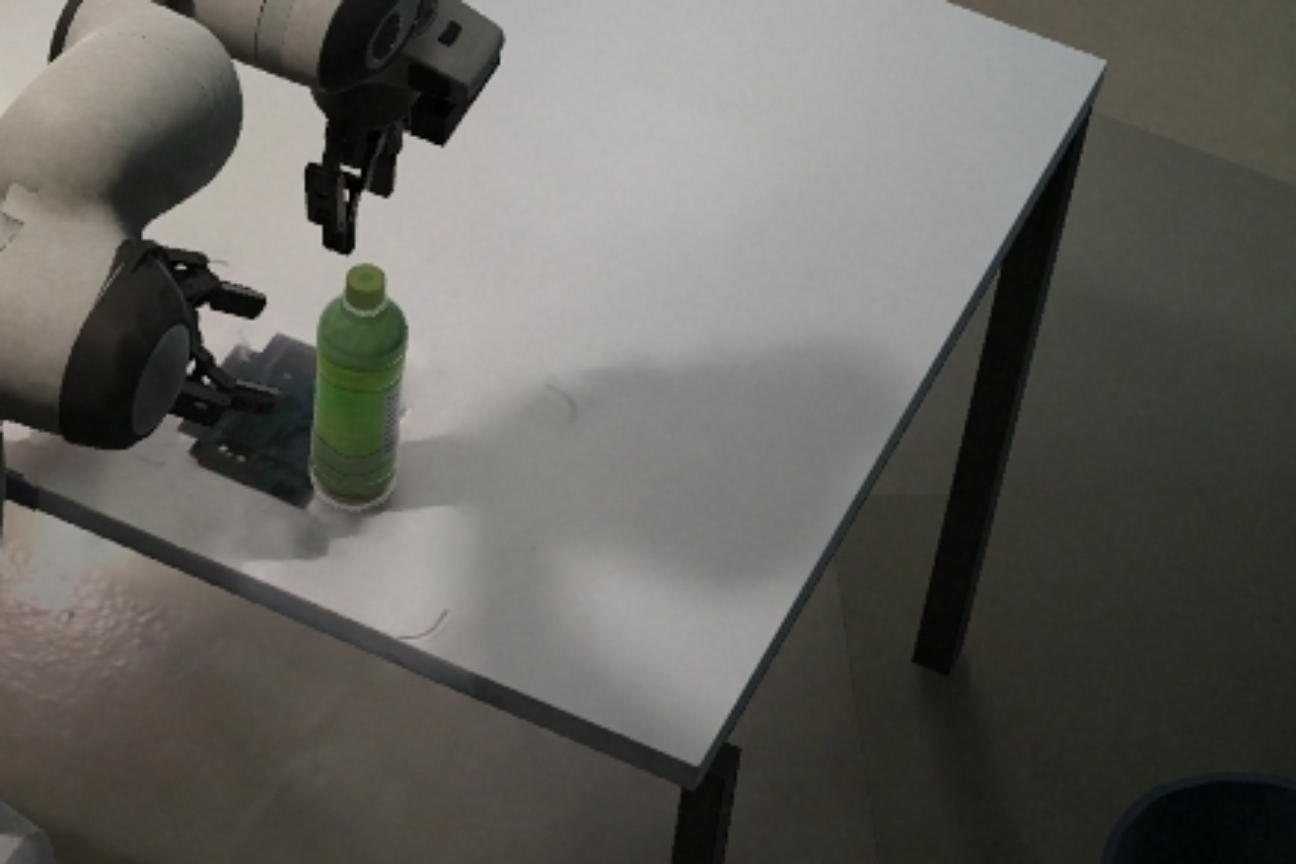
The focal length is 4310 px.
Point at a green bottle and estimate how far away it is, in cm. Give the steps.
Location: (371, 392)
Opposite edges: (316, 398), (401, 403)
Apparent size = √((401 - 316)² + (403 - 398)²) = 85 px
Actual size ≈ 6.1 cm
Distance from the camera = focal length · actual size / apparent size = 4310 · 6.1 / 85 = 309.3 cm
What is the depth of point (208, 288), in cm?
307.4
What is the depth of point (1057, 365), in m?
4.35
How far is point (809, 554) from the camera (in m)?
3.17
